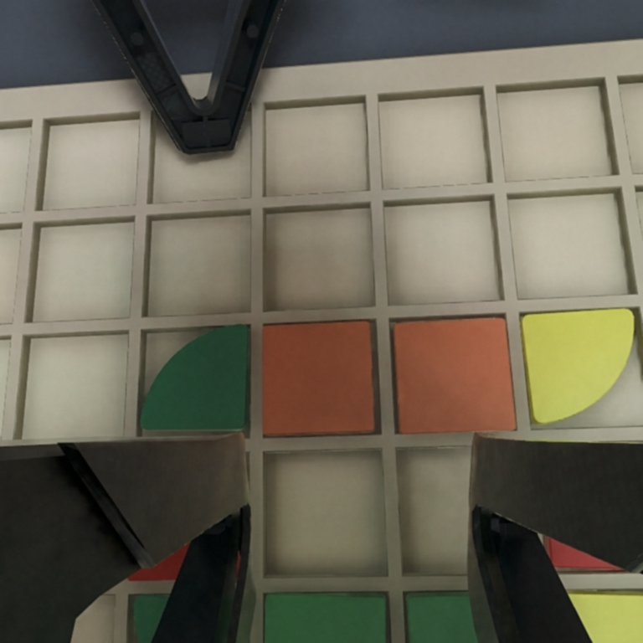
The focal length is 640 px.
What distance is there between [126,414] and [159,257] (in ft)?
0.131

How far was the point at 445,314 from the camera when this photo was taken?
14.9 centimetres

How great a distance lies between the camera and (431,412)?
0.142 metres

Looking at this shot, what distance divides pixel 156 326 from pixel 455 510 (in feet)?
0.266

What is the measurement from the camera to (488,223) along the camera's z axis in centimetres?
15.7

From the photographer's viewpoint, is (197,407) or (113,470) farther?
(197,407)

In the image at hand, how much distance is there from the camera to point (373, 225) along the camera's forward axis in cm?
15.6

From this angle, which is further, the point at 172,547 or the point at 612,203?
the point at 612,203

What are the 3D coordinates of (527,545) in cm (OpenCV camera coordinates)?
(2.6, 2.8, 8.1)

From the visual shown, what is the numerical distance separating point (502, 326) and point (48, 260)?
0.114m

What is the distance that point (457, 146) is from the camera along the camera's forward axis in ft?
0.533

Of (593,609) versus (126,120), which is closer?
(593,609)

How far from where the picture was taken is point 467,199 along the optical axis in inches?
6.19

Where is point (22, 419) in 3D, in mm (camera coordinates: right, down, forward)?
(-72, 24, 155)

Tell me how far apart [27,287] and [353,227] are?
0.083 metres

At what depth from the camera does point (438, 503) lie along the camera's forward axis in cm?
14.2

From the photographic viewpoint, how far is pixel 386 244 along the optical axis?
6.21 inches
